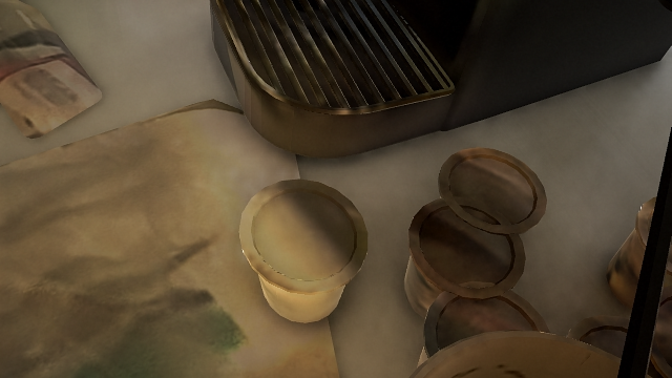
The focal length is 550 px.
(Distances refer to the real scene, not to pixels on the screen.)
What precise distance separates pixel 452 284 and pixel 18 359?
0.189 meters

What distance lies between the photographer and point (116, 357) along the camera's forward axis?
0.792ft

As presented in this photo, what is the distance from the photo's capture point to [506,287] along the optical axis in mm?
236

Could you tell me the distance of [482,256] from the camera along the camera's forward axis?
9.65 inches

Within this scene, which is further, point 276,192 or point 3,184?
point 3,184

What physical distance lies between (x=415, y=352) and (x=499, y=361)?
11.8 centimetres

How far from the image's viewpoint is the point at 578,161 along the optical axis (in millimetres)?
351

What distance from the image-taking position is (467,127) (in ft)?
1.178

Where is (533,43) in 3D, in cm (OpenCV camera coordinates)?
(11.6, -8.5, 32.4)

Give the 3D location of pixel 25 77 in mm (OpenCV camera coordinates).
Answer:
(-189, -68, 336)

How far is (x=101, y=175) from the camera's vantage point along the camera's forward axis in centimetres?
30.1

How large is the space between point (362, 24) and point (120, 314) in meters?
0.222

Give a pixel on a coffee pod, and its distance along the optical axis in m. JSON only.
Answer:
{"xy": [483, 184], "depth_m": 0.270}

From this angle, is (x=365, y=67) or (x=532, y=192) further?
(x=365, y=67)

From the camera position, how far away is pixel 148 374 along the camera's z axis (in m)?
0.238

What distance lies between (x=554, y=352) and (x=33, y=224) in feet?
0.819

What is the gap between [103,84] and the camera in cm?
34.8
